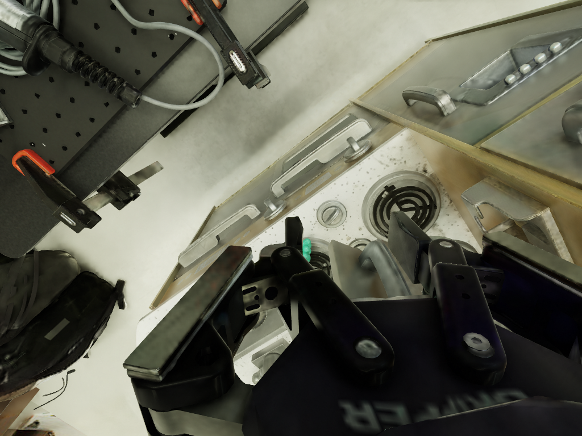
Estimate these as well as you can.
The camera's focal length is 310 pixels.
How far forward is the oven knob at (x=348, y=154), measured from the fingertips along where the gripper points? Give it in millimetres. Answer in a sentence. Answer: Moving straight along its axis, the tool tip reaches the level of the oven knob at (x=348, y=154) after 386 mm.
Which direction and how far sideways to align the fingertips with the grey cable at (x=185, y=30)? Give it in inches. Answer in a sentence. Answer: The lateral move that lines the hand up with the grey cable at (x=185, y=30) is 4.6 in left.
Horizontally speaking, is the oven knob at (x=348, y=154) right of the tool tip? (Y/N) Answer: Y
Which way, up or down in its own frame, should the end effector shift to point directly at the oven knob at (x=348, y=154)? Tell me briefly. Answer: Move down.
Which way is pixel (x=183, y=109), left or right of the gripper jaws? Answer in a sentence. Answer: The side of the gripper that pixel (x=183, y=109) is on is the left.
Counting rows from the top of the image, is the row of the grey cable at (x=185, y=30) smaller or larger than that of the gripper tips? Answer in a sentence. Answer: The row number is smaller for the grey cable at (x=185, y=30).
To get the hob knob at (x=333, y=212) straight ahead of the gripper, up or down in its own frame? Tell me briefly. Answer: It's down in the gripper's frame.
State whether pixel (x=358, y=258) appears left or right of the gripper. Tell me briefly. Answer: To grasp pixel (x=358, y=258), the jaws have to slide right.
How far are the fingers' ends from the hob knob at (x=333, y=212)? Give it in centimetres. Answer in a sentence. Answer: From the fingertips, the distance to the hob knob at (x=333, y=212) comes to 35.9 cm.
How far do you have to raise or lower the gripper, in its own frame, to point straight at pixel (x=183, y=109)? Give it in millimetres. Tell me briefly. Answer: Shift 50 mm up.
